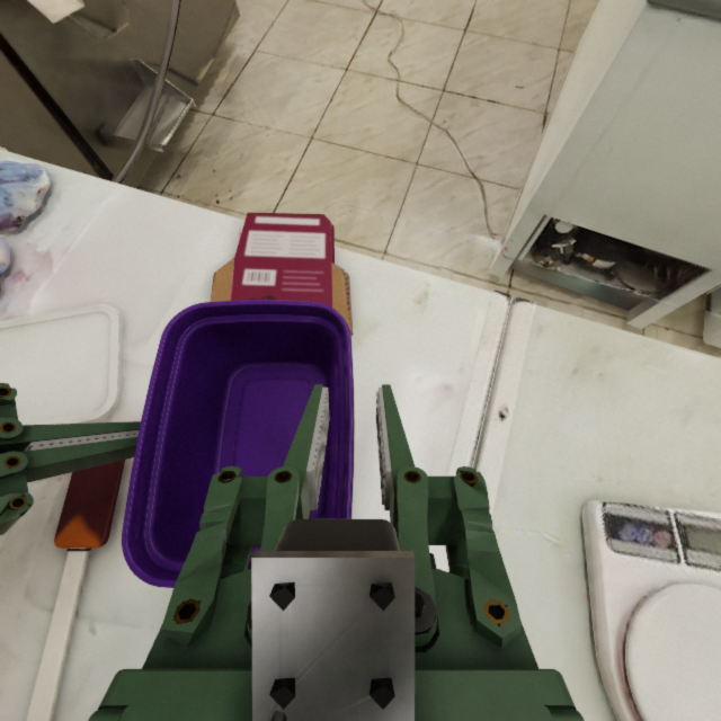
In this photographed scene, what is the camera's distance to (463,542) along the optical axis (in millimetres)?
135

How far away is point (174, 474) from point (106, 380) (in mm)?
203

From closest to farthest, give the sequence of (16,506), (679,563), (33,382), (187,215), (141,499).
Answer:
1. (16,506)
2. (141,499)
3. (679,563)
4. (33,382)
5. (187,215)

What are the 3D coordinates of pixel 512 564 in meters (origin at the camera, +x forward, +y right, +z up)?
(0.313, 0.132, -0.178)

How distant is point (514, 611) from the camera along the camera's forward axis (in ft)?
0.285

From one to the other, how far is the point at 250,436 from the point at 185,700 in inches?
8.47

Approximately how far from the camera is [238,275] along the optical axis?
15.62 inches

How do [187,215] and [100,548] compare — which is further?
[187,215]

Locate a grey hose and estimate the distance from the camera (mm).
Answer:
[172, 15], 1219 mm

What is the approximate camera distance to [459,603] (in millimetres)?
93

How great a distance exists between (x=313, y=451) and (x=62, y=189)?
0.537m

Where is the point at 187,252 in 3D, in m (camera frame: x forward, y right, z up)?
(0.424, -0.204, 0.127)

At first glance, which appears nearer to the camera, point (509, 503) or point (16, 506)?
point (16, 506)

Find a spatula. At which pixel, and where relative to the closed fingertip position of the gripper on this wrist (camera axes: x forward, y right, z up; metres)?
(85,509), offset (0.118, -0.241, -0.108)

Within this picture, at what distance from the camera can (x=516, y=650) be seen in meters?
0.083

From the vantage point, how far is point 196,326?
0.248 metres

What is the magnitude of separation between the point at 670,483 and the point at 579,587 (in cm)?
13.2

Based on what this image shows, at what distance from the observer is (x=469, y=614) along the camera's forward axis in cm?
9.1

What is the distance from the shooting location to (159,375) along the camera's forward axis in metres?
0.225
